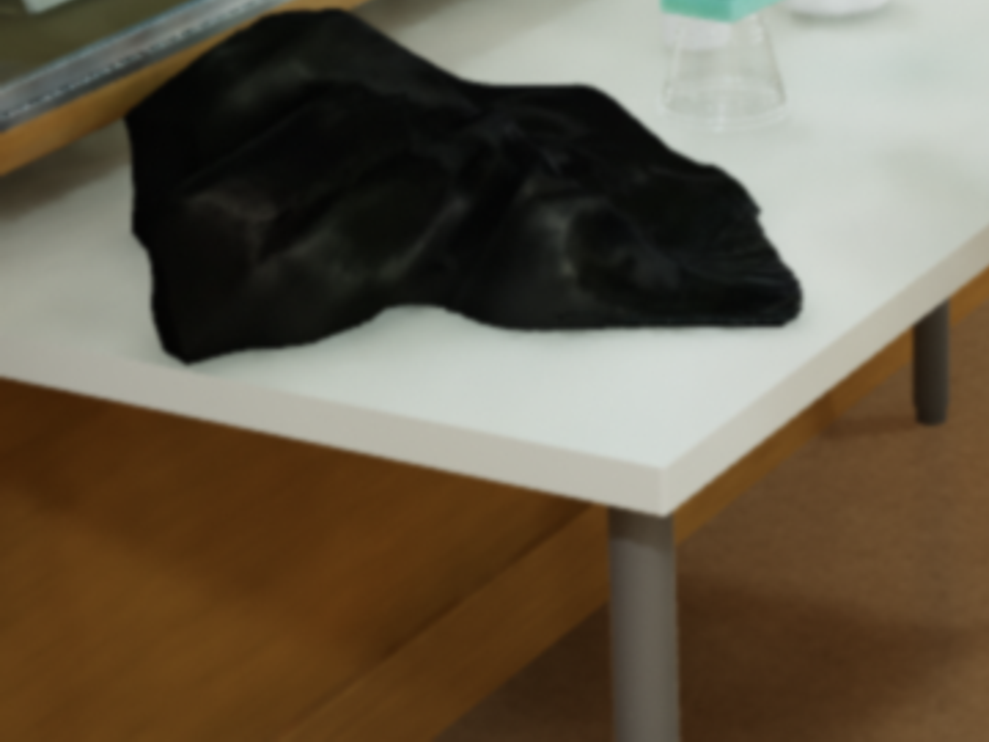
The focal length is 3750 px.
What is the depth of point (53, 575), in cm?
290.8
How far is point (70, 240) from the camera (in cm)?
242.9
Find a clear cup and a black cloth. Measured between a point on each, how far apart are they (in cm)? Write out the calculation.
Clear cup: pixel (721, 67), depth: about 262.4 cm
Black cloth: pixel (353, 149), depth: about 229.1 cm
Offset in the image plane: about 21.7 cm
Depth offset = 262.4 - 229.1 = 33.3 cm
Total distance = sqrt(offset in the image plane^2 + depth offset^2) = sqrt(21.7^2 + 33.3^2) = 39.7 cm
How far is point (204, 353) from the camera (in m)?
2.23
